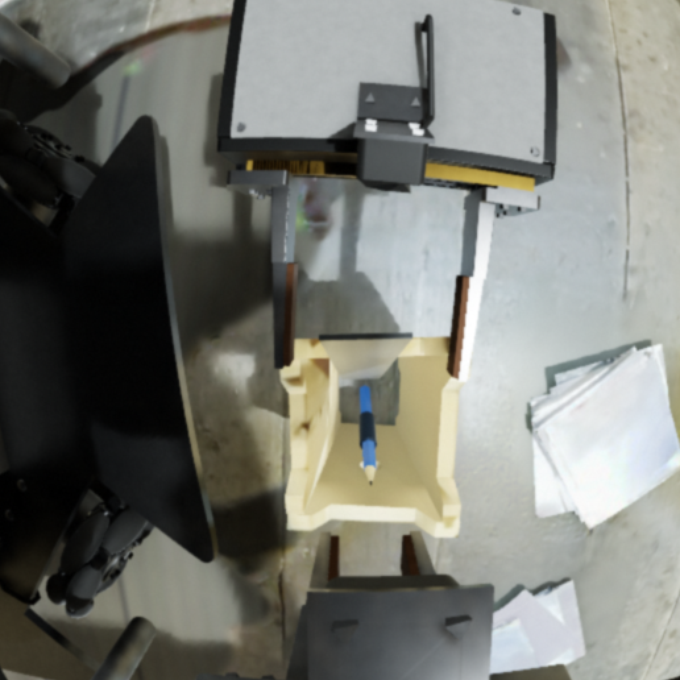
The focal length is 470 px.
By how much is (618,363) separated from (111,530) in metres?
0.42

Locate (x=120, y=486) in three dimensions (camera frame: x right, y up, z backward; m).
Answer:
(-0.136, -0.087, -0.257)

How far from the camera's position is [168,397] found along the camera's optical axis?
25.3 centimetres

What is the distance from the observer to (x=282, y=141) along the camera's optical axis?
180 millimetres

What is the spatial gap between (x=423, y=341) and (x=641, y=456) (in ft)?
0.94

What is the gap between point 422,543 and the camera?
0.15 m

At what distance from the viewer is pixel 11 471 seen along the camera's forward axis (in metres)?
0.26

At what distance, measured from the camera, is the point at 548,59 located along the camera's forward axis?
168 millimetres

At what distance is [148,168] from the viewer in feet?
0.81

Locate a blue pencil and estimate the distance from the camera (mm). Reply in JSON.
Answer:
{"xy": [367, 432], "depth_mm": 317}

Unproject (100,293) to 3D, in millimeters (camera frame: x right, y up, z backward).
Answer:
(-139, 30, -250)

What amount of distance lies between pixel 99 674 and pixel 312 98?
0.32 metres

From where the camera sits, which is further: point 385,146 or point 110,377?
point 110,377

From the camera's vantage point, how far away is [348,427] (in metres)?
0.38

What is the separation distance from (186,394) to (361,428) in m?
0.13

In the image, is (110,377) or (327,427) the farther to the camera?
(327,427)

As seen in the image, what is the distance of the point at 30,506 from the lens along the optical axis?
0.26m

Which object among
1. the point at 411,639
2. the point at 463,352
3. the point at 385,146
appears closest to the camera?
the point at 411,639
